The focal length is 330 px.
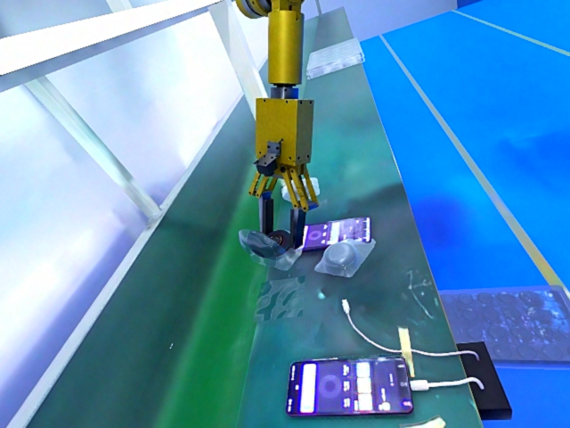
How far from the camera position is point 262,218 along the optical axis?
57.8cm

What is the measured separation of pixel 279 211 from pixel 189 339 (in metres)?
0.356

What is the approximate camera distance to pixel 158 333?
617mm

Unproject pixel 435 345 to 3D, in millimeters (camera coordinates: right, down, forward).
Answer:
(196, 171, 433)

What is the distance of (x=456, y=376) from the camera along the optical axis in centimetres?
39.6

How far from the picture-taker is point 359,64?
1630mm

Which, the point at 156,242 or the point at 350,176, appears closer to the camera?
the point at 350,176

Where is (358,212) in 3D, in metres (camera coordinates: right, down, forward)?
(0.156, -0.003, 0.706)

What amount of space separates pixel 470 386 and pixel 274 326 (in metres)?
0.280

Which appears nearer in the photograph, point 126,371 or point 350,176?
point 126,371

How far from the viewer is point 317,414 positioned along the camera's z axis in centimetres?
40.6

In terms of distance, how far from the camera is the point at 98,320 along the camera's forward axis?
0.705 metres

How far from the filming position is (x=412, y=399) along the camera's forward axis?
39.1 centimetres

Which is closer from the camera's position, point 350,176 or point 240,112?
point 350,176

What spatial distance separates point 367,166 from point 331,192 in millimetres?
125

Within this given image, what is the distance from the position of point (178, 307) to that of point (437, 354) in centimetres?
46.7

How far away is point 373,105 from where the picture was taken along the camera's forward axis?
1151 mm
